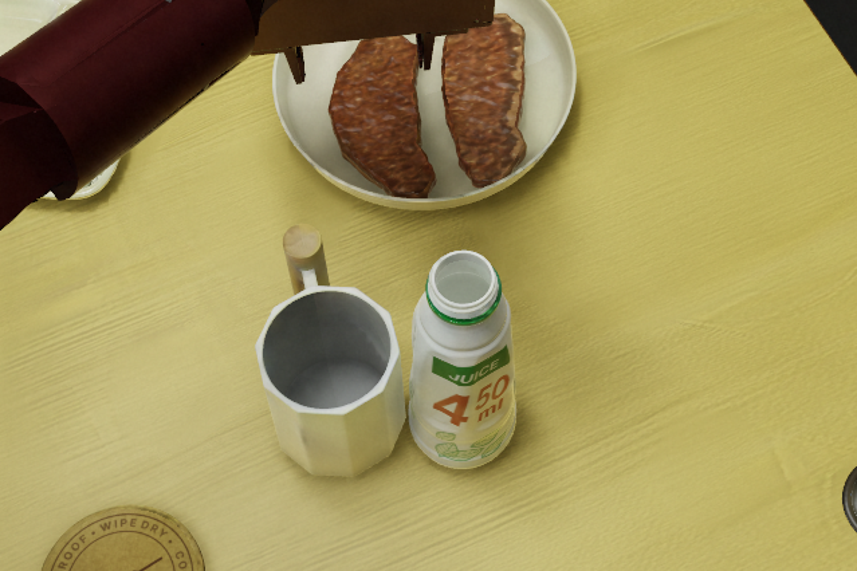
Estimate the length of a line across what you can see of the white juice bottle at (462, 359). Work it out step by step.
Actual size ≈ 5.6 cm
Opposite edges: (413, 359), (513, 359)
Size in the image = 513 - 413 = 100 px
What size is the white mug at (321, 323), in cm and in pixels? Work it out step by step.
Actual size ≈ 15.8 cm
Opposite edges: (299, 223), (355, 475)
Size in the image = √((355 - 299)² + (475 - 223)²) = 258 px
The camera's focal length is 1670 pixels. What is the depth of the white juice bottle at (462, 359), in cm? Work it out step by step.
Depth = focal length · actual size / size in the image = 1670 · 5.6 / 100 = 93.5 cm
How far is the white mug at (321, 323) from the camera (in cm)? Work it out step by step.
Depth = focal length · actual size / size in the image = 1670 · 15.8 / 258 = 102.3 cm
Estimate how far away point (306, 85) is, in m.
1.185
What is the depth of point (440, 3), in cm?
96.4
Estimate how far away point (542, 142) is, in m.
1.158
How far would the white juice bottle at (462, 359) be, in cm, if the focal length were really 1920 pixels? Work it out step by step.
Depth = focal length · actual size / size in the image = 1920 · 5.6 / 100 = 107.5 cm
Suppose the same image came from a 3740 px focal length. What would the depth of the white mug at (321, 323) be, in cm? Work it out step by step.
Depth = focal length · actual size / size in the image = 3740 · 15.8 / 258 = 229.0 cm
